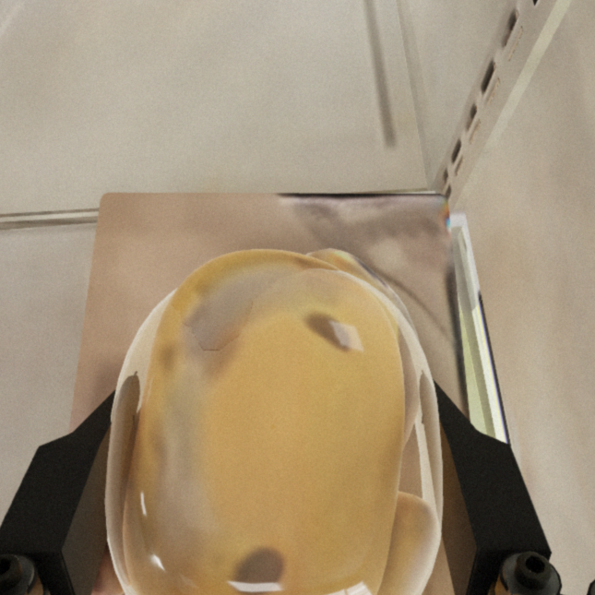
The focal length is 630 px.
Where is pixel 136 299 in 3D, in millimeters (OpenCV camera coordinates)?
(-53, 1, 209)

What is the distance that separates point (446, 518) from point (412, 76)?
0.340 meters

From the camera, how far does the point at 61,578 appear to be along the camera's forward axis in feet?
0.356

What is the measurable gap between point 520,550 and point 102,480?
0.081 metres

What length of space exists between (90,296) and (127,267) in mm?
15

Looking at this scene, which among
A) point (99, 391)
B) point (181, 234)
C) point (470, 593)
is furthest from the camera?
point (181, 234)

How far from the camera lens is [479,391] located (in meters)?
0.309

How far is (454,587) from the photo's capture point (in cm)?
12.1

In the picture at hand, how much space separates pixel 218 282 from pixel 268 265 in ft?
0.041

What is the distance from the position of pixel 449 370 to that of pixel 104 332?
111 mm

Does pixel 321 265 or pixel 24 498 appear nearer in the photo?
pixel 24 498

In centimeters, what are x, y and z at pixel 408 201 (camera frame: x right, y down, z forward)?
(3.9, -3.4, 22.5)

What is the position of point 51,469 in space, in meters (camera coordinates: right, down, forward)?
(-0.048, 0.033, 0.122)

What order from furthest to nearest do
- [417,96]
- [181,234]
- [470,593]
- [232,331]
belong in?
[417,96] → [181,234] → [232,331] → [470,593]

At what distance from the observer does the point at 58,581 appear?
0.357 feet

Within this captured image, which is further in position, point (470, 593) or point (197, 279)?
point (197, 279)

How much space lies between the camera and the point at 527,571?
0.098 meters

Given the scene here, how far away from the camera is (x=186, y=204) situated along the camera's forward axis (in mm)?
223

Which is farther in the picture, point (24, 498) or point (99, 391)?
point (99, 391)

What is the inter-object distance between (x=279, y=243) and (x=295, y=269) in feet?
0.245

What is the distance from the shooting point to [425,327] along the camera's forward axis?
0.674 ft

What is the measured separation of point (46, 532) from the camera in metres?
0.108

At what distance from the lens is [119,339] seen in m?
0.203
